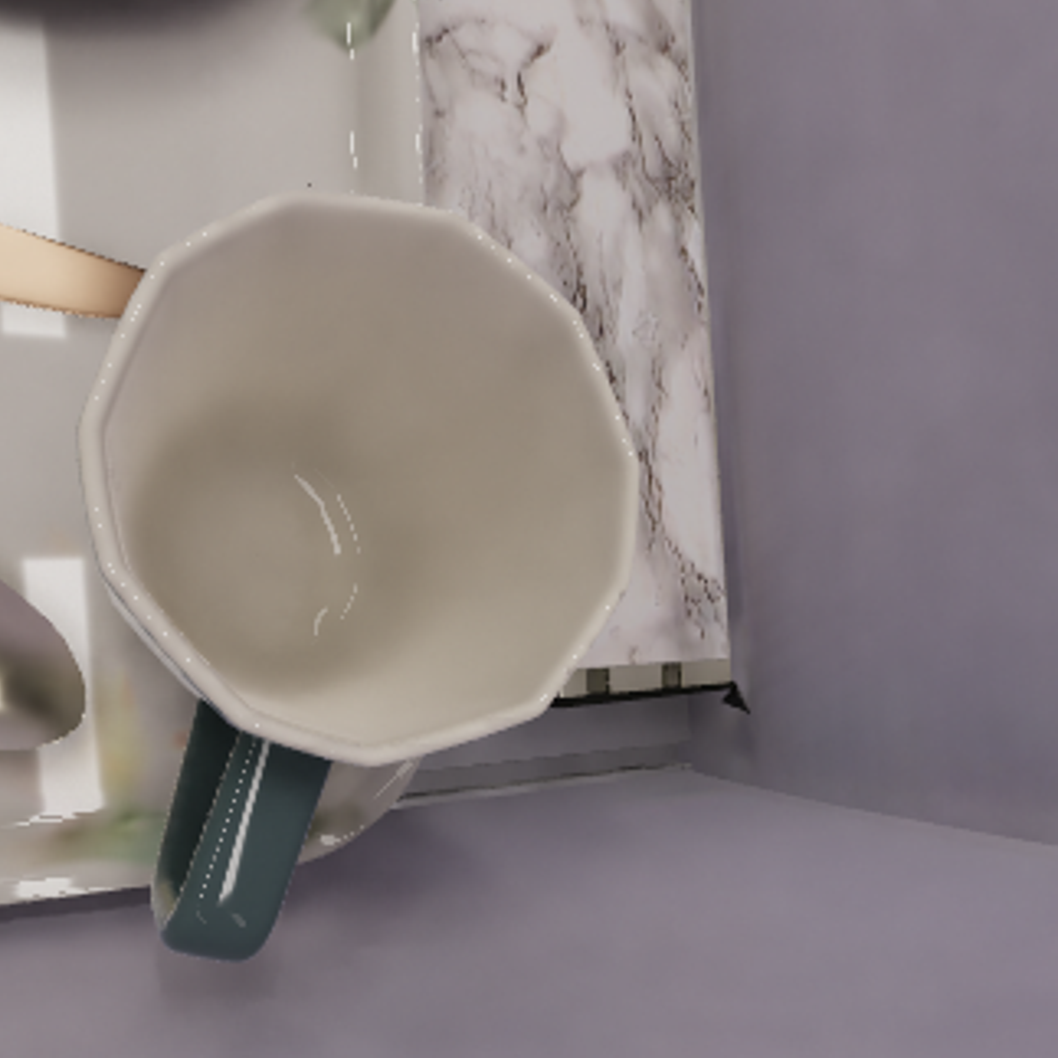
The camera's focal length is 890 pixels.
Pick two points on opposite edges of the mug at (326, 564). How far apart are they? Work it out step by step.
Actual size ~ 8.2 cm
Opposite edges: (111, 602), (638, 511)
Size in the image = sqrt((638 - 111)**2 + (602 - 511)**2) = 535 px
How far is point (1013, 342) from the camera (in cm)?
22.0
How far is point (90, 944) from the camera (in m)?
0.187
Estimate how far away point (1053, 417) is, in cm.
21.2
